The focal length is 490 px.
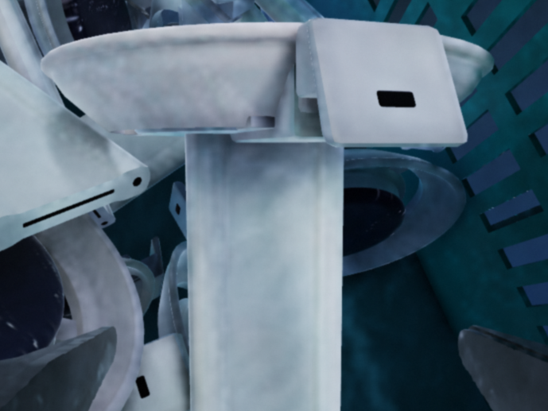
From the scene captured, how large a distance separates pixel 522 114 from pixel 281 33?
139 mm

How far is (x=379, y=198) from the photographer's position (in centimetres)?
22.4

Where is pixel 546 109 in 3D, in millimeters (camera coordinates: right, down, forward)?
(100, -35, 180)

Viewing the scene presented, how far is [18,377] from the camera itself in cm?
7.1

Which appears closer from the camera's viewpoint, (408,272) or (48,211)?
(48,211)

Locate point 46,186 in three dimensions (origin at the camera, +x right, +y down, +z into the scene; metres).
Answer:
(-0.061, -0.005, 0.128)

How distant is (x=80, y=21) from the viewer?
251mm

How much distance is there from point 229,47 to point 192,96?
0.015m

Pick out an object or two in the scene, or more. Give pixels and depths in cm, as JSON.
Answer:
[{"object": "lid fitting", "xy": [247, 269], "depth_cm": 15.7}]

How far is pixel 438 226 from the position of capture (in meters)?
0.266

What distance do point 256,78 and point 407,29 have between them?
30mm

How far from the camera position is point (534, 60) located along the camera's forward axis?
177mm

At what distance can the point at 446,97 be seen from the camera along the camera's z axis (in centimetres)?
8.8

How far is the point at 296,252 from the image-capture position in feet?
0.529

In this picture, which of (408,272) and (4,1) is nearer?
(4,1)

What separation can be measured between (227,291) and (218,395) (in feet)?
0.112

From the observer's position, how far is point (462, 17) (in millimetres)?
206

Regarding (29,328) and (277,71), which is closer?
(277,71)
